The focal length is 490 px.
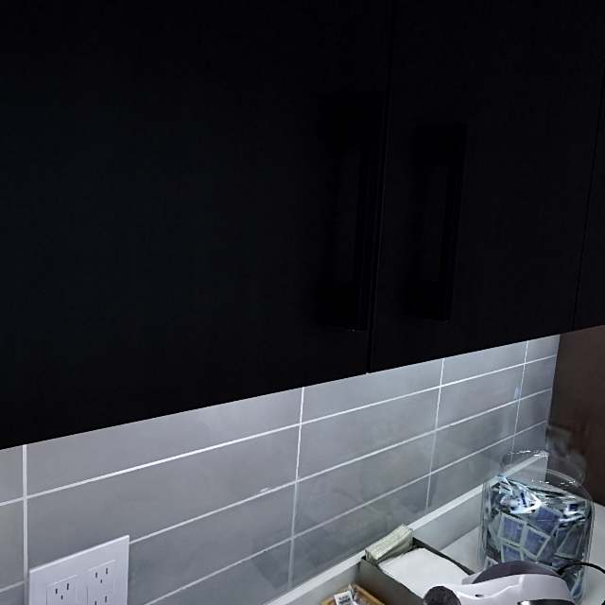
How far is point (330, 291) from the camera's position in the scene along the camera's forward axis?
33.7cm

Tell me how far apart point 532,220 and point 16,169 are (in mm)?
504

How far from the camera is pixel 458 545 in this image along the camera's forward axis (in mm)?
1170

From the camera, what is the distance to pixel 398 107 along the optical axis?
369 mm

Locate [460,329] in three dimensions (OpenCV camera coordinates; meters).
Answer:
(0.153, 0.026, 0.470)

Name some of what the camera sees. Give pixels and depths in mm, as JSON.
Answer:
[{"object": "napkins", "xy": [372, 552], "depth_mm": 929}]

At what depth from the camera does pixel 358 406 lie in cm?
89.9

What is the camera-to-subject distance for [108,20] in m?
0.228

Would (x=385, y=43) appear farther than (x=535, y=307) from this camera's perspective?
No

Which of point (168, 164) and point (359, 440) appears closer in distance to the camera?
point (168, 164)

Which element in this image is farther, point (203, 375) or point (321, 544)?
point (321, 544)

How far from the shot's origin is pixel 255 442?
75.1cm

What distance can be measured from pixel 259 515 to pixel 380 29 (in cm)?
70.0

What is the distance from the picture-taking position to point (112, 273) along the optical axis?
244mm

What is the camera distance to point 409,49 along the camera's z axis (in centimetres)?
36.9

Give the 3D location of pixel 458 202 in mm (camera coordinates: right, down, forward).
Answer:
(122, -78, 377)

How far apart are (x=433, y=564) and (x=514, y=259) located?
2.244 feet

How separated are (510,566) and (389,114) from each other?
55.9 centimetres
